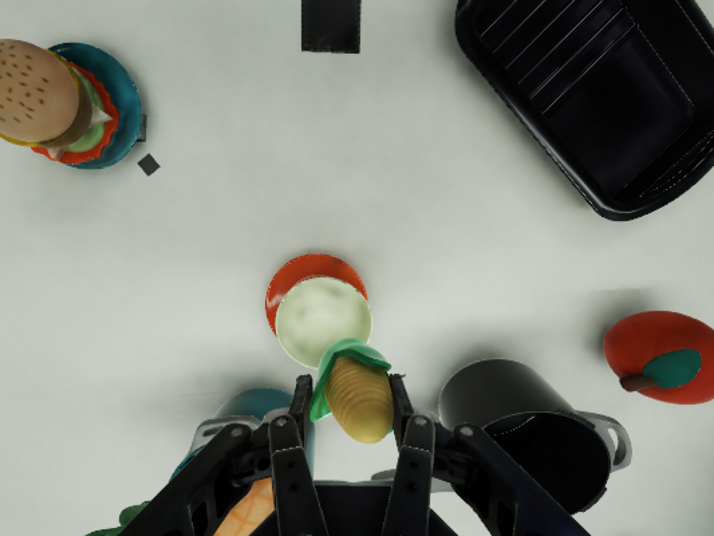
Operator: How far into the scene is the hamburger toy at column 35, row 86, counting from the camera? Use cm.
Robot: 18.6
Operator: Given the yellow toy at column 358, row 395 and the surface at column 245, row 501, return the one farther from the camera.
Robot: surface at column 245, row 501
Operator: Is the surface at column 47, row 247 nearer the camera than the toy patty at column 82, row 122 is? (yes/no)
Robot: no
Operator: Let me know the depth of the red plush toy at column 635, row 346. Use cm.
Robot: 26.0
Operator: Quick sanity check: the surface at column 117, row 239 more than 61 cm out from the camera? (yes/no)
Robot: no
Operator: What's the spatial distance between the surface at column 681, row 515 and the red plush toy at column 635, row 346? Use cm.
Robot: 28.0
